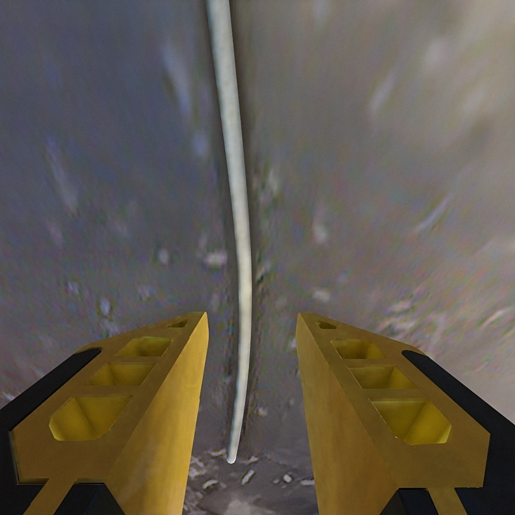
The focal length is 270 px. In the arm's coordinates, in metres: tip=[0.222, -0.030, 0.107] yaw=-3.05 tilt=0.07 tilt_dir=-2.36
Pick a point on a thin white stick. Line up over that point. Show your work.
Thin white stick: pixel (222, 38)
Spot straight below the gripper: (249, 292)
Offset right in the image ≈ -0.007 m
Offset up in the image ≈ 0.083 m
Image right, in the arm's axes = (cos(yaw), sin(yaw)) = (cos(-3.05), sin(-3.05)) = (-0.996, -0.091)
Image up, in the arm's axes = (-sin(yaw), cos(yaw)) = (0.091, -0.996)
Move = offset right * image right + offset up * image up = -0.007 * (-0.996, -0.091) + 0.083 * (0.091, -0.996) = (0.015, -0.082) m
Goal = tip + move = (0.222, -0.030) + (0.015, -0.082) = (0.237, -0.112) m
Length of the move = sqrt(0.015^2 + (-0.082)^2) = 0.083 m
Lined up before the move (within 0.02 m)? 0.083 >= 0.02, so no
